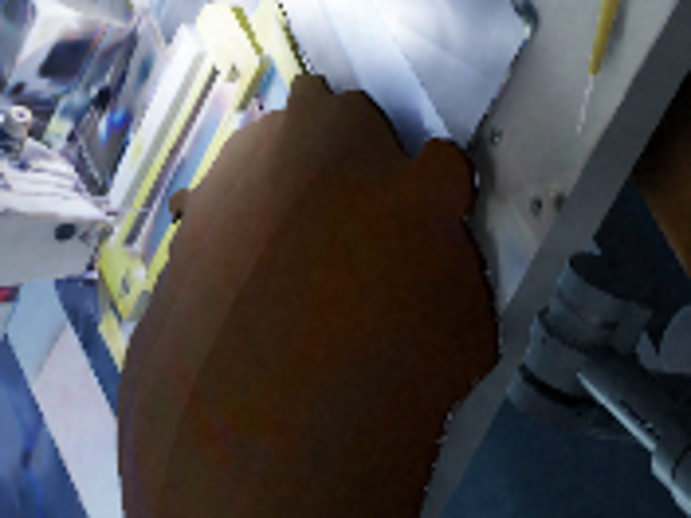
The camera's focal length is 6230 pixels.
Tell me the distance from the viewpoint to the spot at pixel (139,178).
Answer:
roughly 4.73m
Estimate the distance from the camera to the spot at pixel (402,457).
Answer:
roughly 4.43m
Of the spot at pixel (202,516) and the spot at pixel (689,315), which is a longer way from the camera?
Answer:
the spot at pixel (202,516)
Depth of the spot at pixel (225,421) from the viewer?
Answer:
roughly 4.56m
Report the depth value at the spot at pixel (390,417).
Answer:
roughly 4.43m
